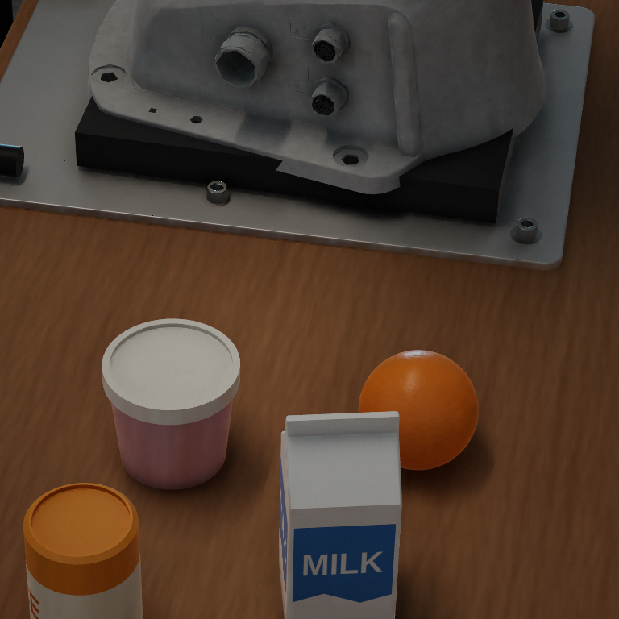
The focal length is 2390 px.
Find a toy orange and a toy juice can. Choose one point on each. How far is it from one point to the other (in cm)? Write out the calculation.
Toy orange: pixel (440, 385), depth ≈ 97.3 cm
Toy juice can: pixel (60, 528), depth ≈ 87.4 cm
Gap in the image plane ≈ 15.0 cm
Depth gap = 97.3 - 87.4 = 9.9 cm
Straight-line distance = √(gap in the image plane² + depth gap²) = √(15.0² + 9.9²) = 18.0 cm
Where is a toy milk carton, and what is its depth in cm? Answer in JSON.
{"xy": [322, 546], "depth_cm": 89.2}
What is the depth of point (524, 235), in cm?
111.1
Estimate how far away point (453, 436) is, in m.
0.976
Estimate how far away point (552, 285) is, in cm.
109.6
